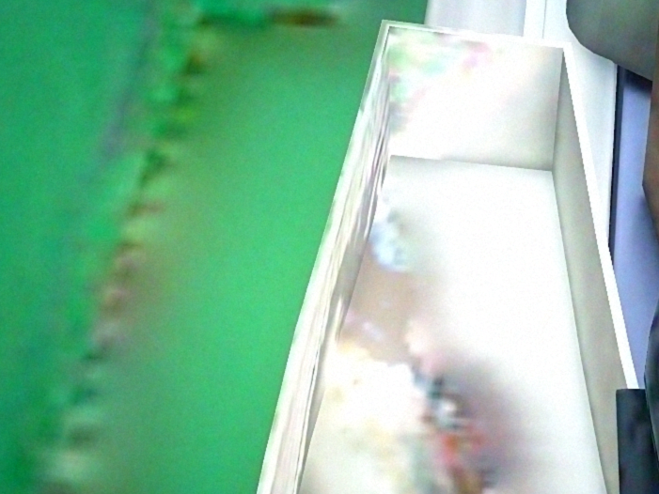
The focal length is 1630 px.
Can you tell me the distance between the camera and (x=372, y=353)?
0.365m

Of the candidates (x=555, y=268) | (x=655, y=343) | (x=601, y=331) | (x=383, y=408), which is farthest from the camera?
(x=555, y=268)

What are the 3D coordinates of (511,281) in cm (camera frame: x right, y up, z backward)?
(4.2, -0.8, -37.7)

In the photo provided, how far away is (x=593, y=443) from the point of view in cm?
34.7

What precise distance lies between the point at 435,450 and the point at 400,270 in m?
0.051

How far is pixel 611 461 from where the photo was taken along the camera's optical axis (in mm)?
331

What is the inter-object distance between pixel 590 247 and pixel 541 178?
59 mm

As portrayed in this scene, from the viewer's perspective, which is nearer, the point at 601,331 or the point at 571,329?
the point at 601,331

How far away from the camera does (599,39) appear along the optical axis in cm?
42.4

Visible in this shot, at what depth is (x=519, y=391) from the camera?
0.356 m

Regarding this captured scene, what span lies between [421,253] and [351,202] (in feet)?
0.118

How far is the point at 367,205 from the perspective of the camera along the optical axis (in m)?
0.377

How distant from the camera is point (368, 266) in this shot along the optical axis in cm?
38.2

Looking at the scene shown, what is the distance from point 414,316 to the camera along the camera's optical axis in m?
0.372

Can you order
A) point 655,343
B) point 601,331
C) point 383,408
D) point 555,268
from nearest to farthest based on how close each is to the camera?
point 655,343
point 601,331
point 383,408
point 555,268

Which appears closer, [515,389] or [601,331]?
[601,331]

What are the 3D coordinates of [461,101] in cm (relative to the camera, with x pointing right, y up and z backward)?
(3.1, 3.4, -38.7)

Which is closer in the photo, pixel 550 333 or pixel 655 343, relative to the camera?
pixel 655 343

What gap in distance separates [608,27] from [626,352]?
131 mm

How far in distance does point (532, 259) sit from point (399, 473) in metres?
0.067

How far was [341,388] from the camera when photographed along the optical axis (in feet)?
1.179

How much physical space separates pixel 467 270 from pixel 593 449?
0.184 ft

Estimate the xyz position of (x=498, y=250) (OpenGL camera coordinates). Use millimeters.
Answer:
(40, -1, -383)
